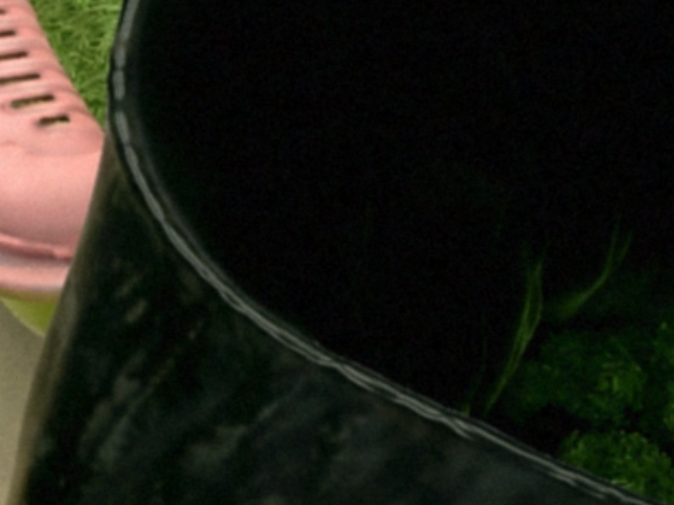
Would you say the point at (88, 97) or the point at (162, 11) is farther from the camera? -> the point at (88, 97)
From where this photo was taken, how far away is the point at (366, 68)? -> 38.7 cm
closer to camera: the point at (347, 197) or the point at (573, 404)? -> the point at (347, 197)
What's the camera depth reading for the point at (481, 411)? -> 51.1 cm
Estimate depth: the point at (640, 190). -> 49.5 cm
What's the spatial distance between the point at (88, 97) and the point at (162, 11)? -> 36.2 cm
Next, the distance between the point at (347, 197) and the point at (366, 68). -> 3.3 cm
